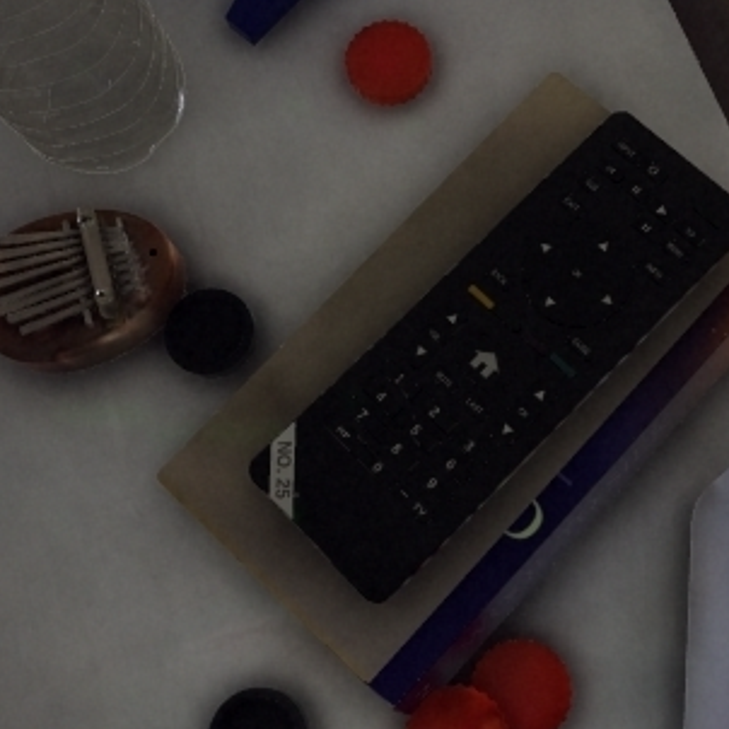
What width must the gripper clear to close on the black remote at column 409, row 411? Approximately 56 mm
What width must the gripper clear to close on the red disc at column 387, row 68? Approximately 32 mm
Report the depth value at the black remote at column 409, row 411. Approximately 265 mm
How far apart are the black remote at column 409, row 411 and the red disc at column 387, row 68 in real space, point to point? Approximately 150 mm
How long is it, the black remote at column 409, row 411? Approximately 158 mm
